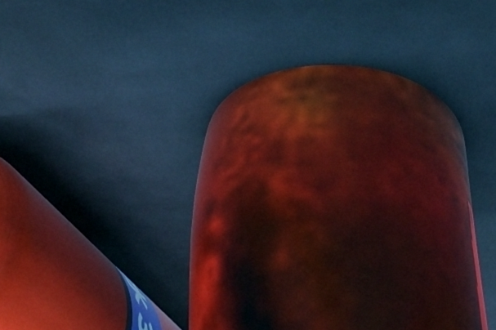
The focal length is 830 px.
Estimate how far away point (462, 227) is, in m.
0.164
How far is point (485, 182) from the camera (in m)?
0.204
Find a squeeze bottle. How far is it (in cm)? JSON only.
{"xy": [382, 263], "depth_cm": 14.7}
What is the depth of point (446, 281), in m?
0.152
